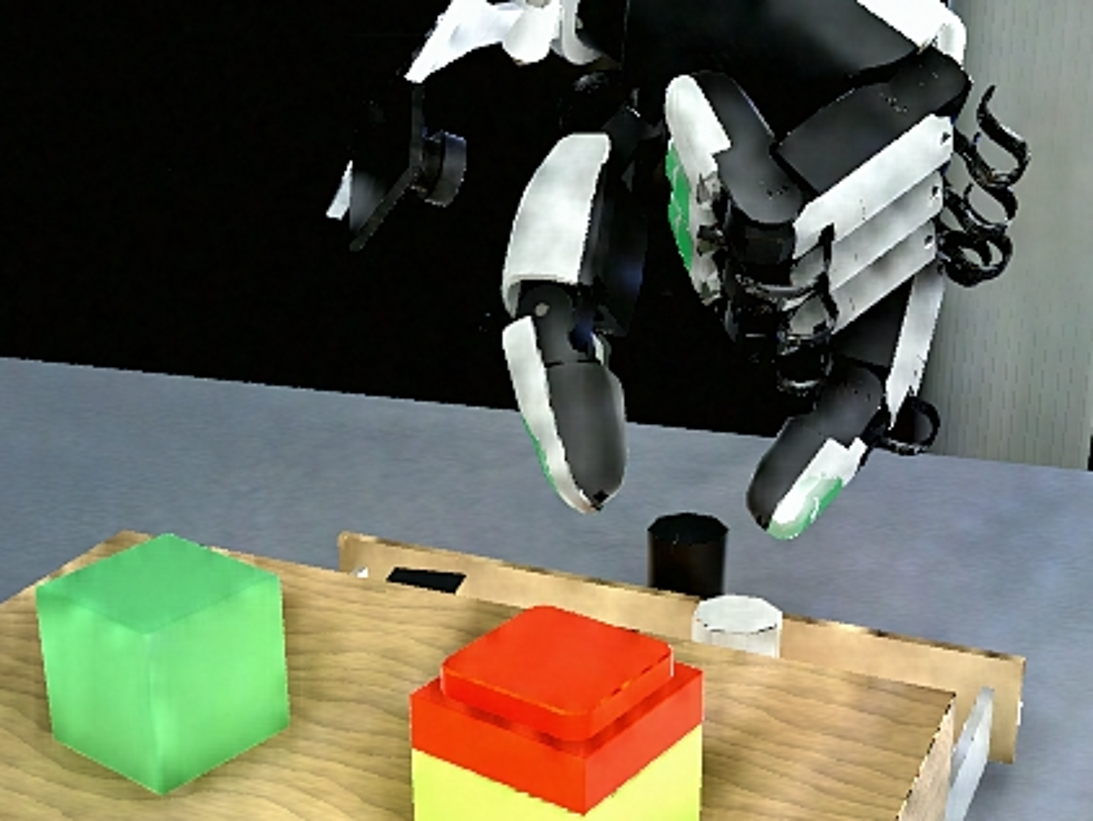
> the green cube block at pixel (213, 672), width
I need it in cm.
Around 4.0 cm
